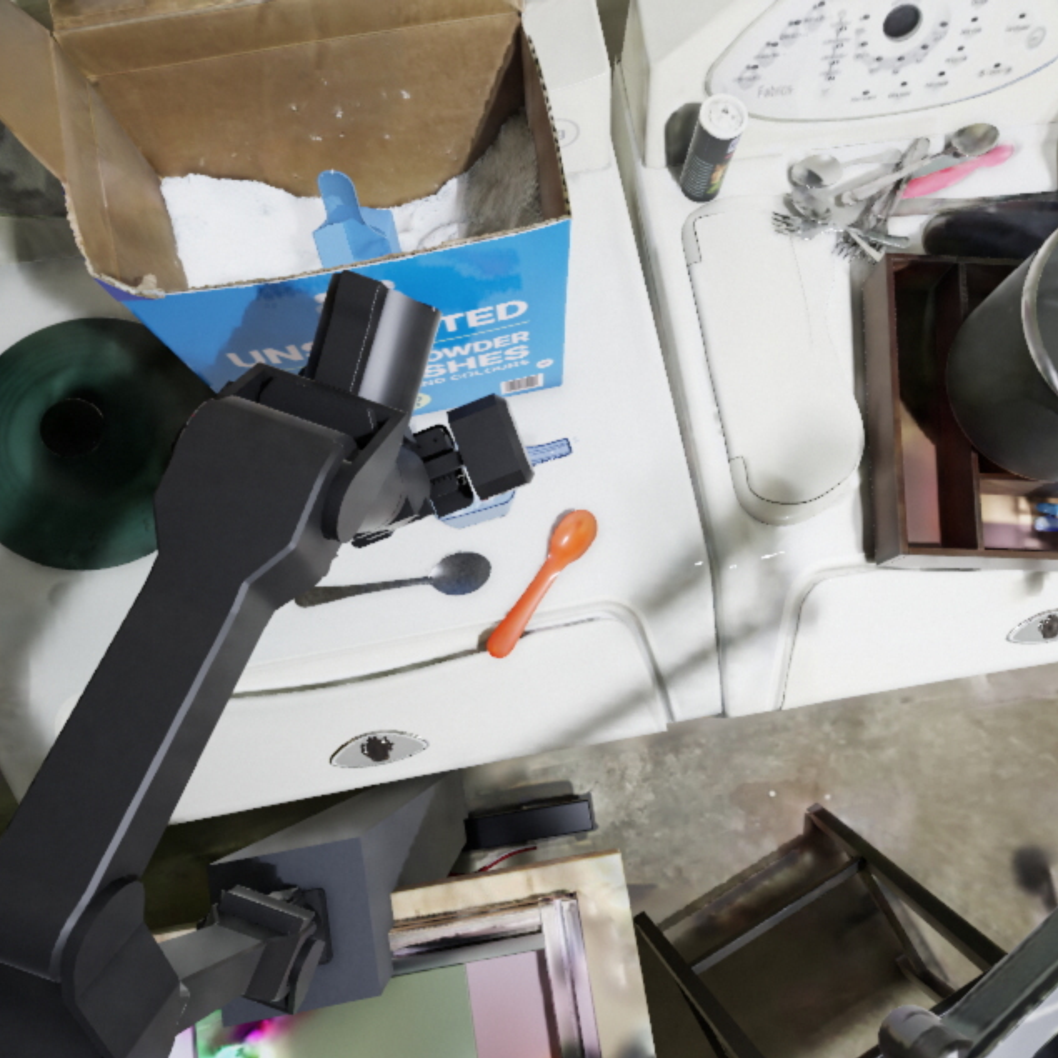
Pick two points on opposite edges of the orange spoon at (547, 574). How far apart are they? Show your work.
Real span ~ 16.2 cm
Edges: (493, 657), (590, 511)
Span in pixels = sqrt((590 - 493)**2 + (657 - 511)**2) = 175 px
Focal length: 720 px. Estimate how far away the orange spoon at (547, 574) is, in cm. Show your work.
Distance from the camera = focal length * real span / span in pixels = 720 * 16.2 / 175 = 66.7 cm
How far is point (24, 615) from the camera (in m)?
0.643
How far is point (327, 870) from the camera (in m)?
0.658
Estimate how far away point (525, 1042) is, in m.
0.723
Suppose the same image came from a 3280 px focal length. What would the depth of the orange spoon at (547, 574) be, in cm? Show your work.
Distance from the camera = focal length * real span / span in pixels = 3280 * 16.2 / 175 = 303.6 cm
